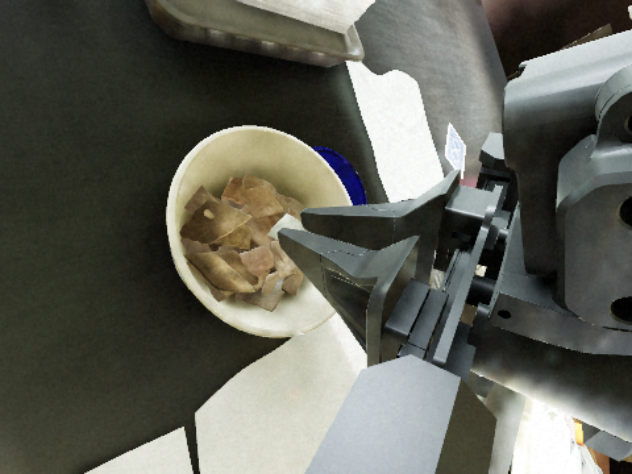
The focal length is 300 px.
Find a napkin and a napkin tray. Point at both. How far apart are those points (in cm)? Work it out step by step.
Napkin: pixel (403, 141), depth ≈ 39.7 cm
Napkin tray: pixel (304, 37), depth ≈ 26.0 cm
Gap in the image plane ≈ 11.8 cm
Depth gap = 39.7 - 26.0 = 13.7 cm
Distance = √(gap in the image plane² + depth gap²) = √(11.8² + 13.7²) = 18.1 cm
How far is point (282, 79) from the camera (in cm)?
26.8
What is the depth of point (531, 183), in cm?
6.1
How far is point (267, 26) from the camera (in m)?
0.232
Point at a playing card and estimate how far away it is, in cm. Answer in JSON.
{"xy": [458, 150], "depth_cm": 53.4}
